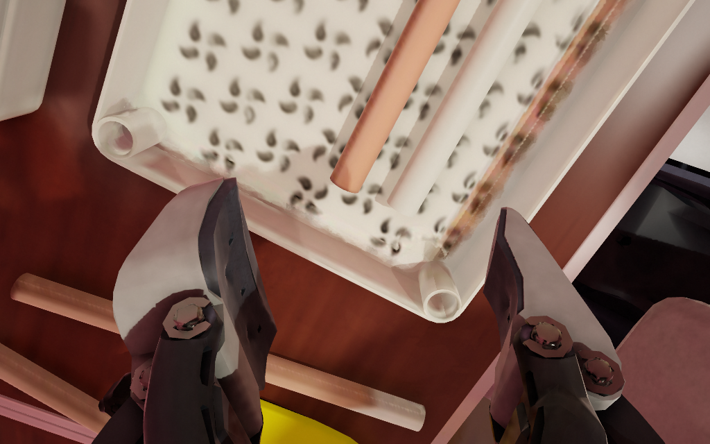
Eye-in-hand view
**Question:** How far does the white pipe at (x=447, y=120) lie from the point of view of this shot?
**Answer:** The depth is 18.8 centimetres.

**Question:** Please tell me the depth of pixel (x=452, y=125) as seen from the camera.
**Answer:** Approximately 18.8 centimetres.

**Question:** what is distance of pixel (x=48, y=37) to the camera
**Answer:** Roughly 19.4 centimetres.

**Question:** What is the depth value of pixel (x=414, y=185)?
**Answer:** The depth is 20.0 centimetres.

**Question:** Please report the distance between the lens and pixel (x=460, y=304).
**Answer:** 20.7 centimetres from the camera.

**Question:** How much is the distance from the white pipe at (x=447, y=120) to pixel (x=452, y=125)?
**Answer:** It comes to 0.3 centimetres.

